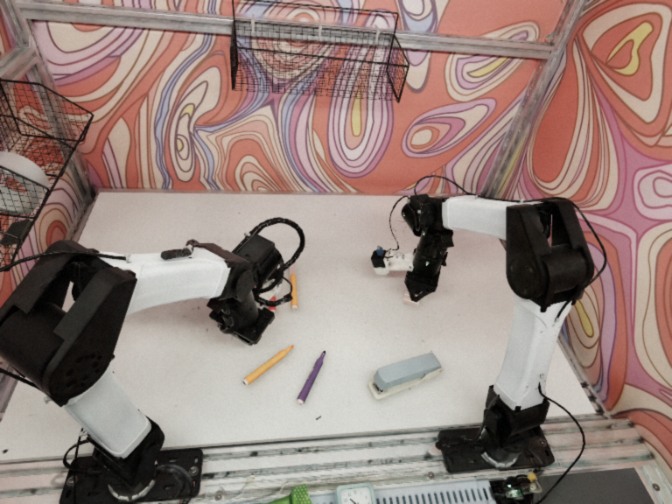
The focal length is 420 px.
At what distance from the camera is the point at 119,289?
38.7 cm

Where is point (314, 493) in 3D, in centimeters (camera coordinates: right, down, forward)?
(-3.5, 39.6, 68.9)

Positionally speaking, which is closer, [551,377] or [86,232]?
[551,377]

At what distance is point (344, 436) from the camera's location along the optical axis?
767 mm

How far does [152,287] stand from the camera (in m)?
0.46

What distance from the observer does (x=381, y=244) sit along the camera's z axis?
1117mm

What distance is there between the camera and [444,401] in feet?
2.70

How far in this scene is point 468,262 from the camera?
1.10 m

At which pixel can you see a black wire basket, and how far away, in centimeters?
(37,214), 62.9 centimeters

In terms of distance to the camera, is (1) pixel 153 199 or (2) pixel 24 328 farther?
(1) pixel 153 199

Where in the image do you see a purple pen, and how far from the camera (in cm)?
[304, 396], 78.3 cm

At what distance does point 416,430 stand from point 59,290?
0.64 metres

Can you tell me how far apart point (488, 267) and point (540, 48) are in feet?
1.79

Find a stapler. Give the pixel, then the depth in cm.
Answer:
(403, 381), 79.7 cm

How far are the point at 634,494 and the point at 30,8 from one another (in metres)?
1.46

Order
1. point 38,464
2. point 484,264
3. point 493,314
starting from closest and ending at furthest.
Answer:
1. point 38,464
2. point 493,314
3. point 484,264

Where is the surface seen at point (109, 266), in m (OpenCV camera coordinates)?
(-0.223, 0.014, 0.414)

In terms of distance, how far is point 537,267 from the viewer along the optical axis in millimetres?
528

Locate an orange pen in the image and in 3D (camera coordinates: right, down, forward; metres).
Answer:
[257, 371], at (-0.151, 0.230, 0.808)

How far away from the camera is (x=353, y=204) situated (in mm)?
1225

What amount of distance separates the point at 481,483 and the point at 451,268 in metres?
0.51
